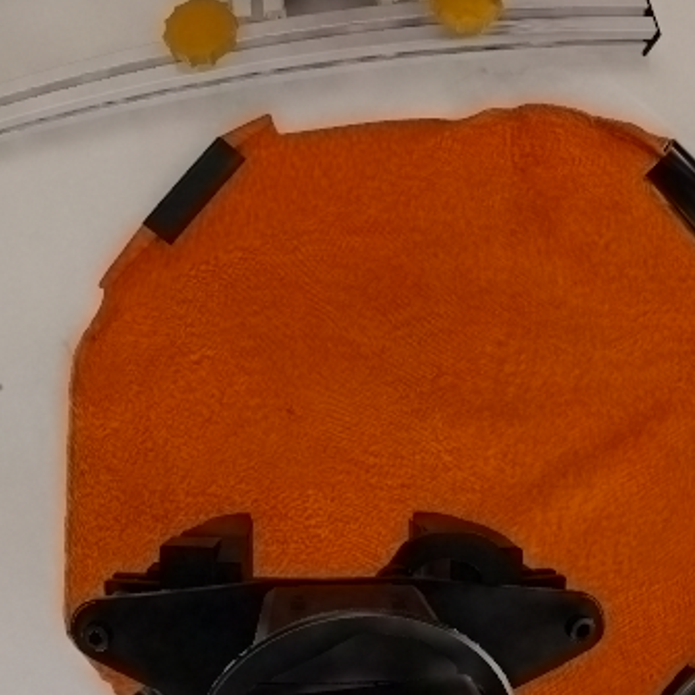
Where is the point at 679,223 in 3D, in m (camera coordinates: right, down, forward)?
(0.138, -0.051, 0.248)

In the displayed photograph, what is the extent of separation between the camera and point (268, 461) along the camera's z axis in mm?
245

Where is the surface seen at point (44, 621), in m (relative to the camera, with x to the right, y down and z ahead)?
(-0.127, 0.117, 0.245)

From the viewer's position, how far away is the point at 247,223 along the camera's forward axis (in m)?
0.254

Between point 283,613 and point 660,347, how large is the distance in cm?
20.4

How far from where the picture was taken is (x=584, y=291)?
24.6cm

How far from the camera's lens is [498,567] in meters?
0.124

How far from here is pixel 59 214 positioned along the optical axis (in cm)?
25.9

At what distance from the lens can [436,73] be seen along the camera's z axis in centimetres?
25.8

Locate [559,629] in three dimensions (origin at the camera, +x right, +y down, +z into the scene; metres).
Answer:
(0.041, 0.054, 0.115)

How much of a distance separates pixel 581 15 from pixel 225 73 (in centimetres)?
15.1

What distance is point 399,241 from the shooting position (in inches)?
9.88

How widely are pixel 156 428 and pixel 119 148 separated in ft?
0.390

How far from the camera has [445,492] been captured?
24.3cm

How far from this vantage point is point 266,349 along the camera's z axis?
0.249 meters

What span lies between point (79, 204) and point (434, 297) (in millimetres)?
151

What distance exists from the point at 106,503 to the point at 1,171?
0.507 feet
